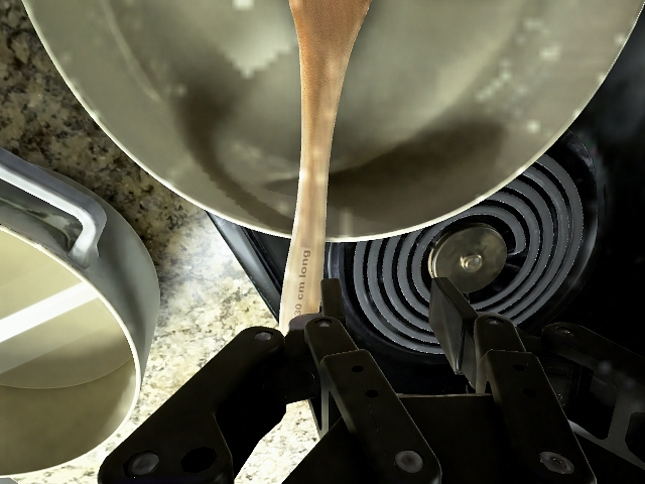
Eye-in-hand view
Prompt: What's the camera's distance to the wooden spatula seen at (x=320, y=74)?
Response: 21.1 cm.

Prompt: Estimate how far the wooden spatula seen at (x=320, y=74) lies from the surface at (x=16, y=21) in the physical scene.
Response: 22.5 cm.

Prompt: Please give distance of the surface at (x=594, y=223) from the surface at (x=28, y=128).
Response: 45.1 cm.

